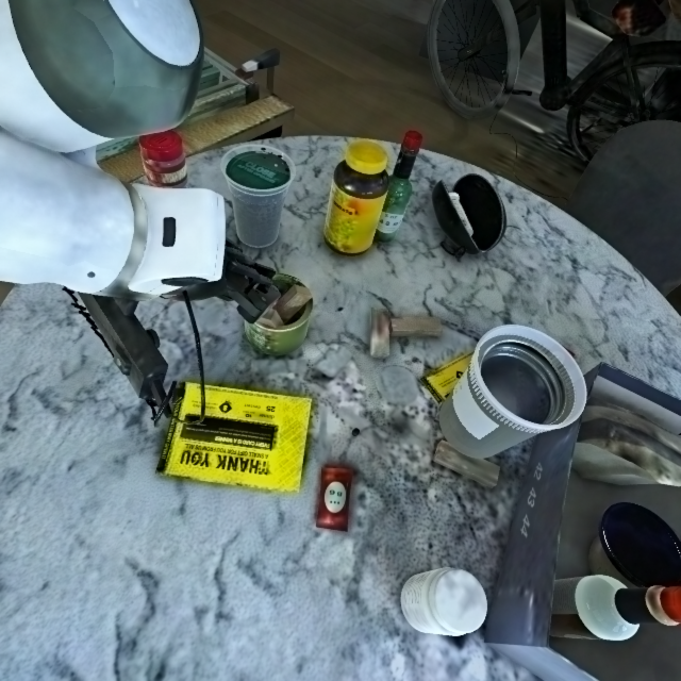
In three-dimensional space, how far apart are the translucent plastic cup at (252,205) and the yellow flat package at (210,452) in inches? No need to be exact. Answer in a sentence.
The direct distance between the translucent plastic cup at (252,205) and the yellow flat package at (210,452) works out to 13in.
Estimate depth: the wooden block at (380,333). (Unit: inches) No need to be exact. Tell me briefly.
The camera depth at the wooden block at (380,333) is 23in.
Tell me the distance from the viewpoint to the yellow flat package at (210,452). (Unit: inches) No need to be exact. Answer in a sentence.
The distance from the camera to the yellow flat package at (210,452) is 18in.
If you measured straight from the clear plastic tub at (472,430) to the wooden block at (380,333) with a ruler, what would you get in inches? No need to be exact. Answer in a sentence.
The direct distance between the clear plastic tub at (472,430) and the wooden block at (380,333) works out to 7in.
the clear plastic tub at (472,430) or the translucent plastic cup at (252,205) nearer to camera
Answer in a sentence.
Of the two, the clear plastic tub at (472,430) and the translucent plastic cup at (252,205), the one nearest the camera is the clear plastic tub.
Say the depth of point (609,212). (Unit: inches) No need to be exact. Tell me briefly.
Measured from the camera, point (609,212) is 49in away.
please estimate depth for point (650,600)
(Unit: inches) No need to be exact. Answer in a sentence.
Judging by eye, point (650,600) is 13in from the camera.
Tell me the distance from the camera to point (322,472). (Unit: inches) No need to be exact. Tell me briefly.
Looking through the camera, point (322,472) is about 19in away.
